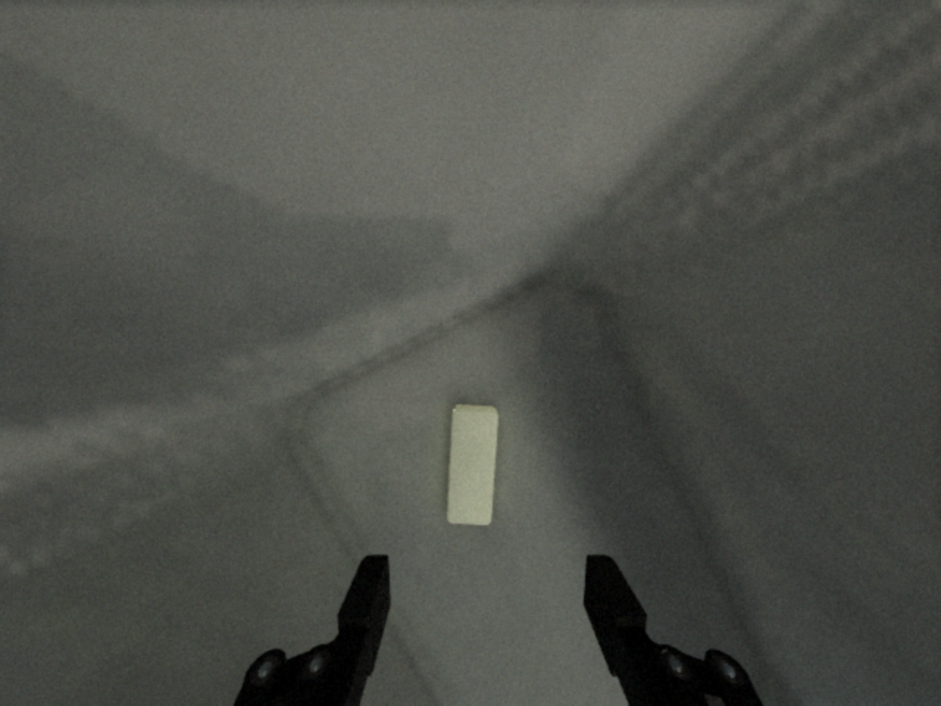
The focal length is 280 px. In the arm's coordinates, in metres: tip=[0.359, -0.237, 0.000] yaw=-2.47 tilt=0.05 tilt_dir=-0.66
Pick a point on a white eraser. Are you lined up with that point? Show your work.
White eraser: at (481, 422)
Spot straight below the gripper: (480, 450)
Offset right in the image ≈ 0.001 m
Offset up in the image ≈ 0.019 m
Image right, in the arm's axes = (cos(yaw), sin(yaw)) = (cos(-2.47), sin(-2.47)) = (-0.783, -0.622)
Image up, in the arm's axes = (-sin(yaw), cos(yaw)) = (0.622, -0.783)
Move = offset right × image right + offset up × image up = 0.001 × (-0.783, -0.622) + 0.019 × (0.622, -0.783) = (0.011, -0.015) m
New position = tip + move = (0.359, -0.237) + (0.011, -0.015) = (0.370, -0.252) m
Length of the move = √(0.011² + (-0.015)²) = 0.019 m
Lined up (within 0.02 m)? 0.019 < 0.02, so yes
